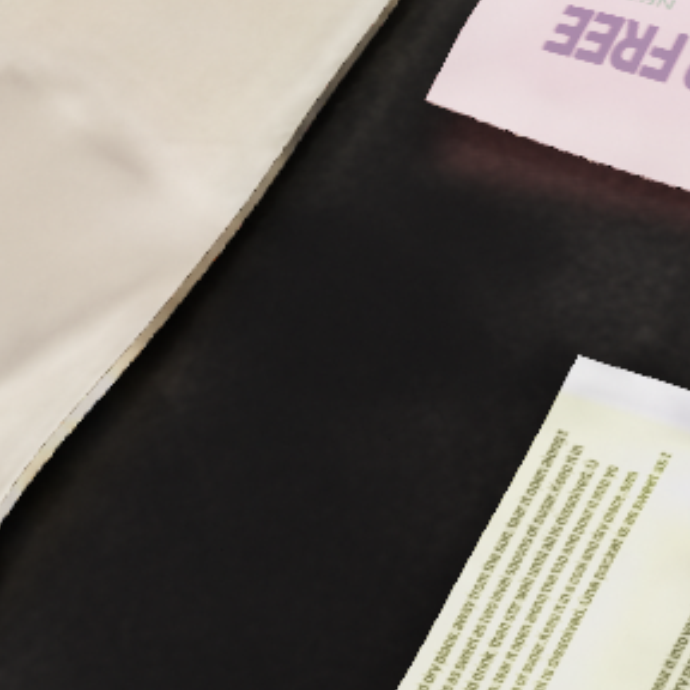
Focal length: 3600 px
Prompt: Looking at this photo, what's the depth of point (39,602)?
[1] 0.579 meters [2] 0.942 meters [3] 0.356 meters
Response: [3] 0.356 meters

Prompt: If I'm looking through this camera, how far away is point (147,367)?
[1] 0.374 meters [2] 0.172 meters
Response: [1] 0.374 meters

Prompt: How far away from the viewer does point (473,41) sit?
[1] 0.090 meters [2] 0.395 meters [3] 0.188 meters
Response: [2] 0.395 meters

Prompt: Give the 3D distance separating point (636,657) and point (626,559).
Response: 0.012 meters

